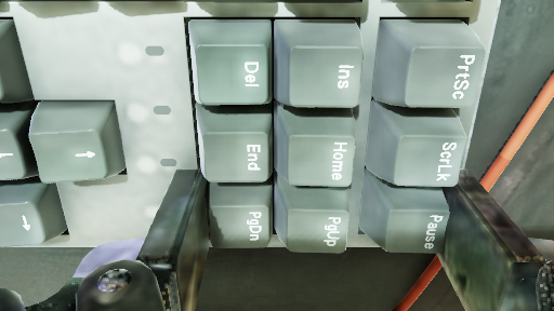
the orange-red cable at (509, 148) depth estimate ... 13.3 cm
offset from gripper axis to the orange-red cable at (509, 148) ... 6.2 cm right / 0.3 cm up
